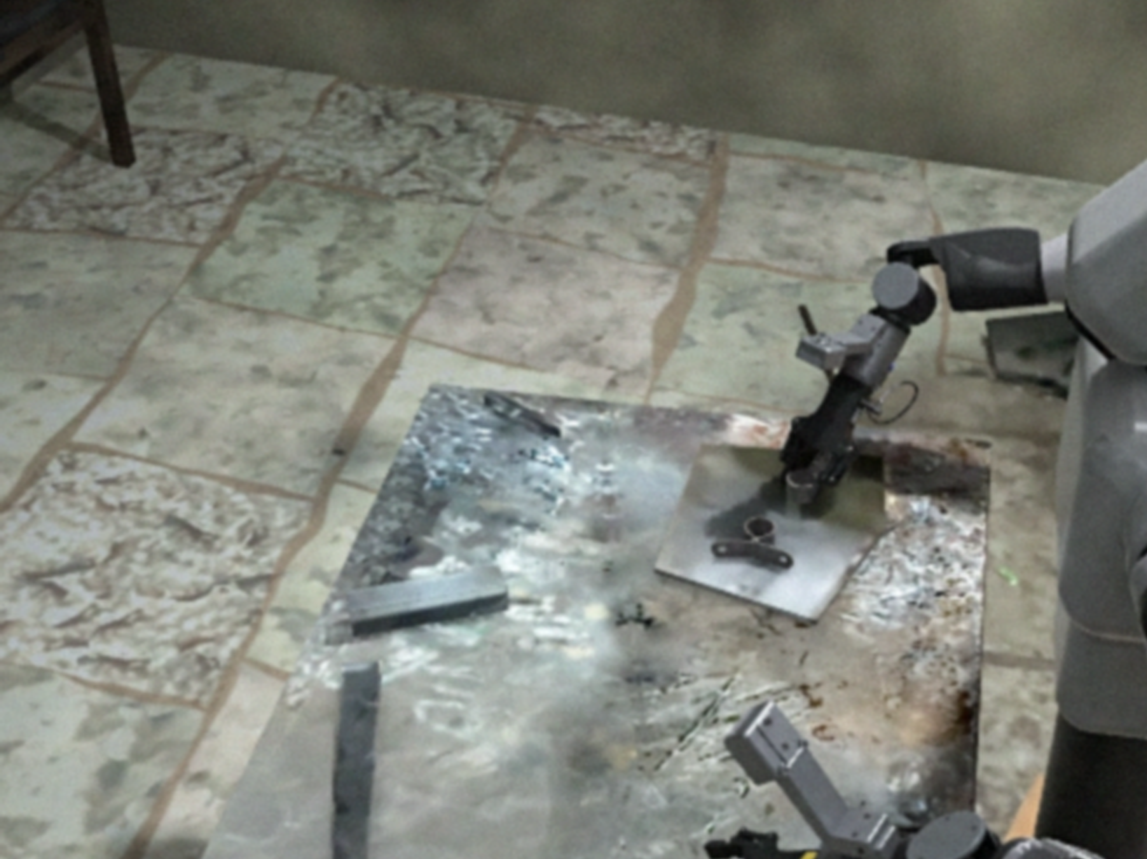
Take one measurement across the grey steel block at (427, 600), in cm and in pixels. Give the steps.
Real span ≈ 17.4 cm
Opposite edges: (348, 613), (507, 587)
Span in pixels = sqrt((507 - 348)^2 + (613 - 587)^2) = 161 px
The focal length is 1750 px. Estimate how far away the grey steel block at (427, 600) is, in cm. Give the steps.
Depth = focal length * real span / span in pixels = 1750 * 17.4 / 161 = 189.1 cm
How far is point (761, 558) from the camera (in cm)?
203.6
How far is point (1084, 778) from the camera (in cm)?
177.5
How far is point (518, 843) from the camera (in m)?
1.708
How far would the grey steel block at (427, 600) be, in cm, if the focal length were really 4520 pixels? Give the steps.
Depth = focal length * real span / span in pixels = 4520 * 17.4 / 161 = 488.5 cm
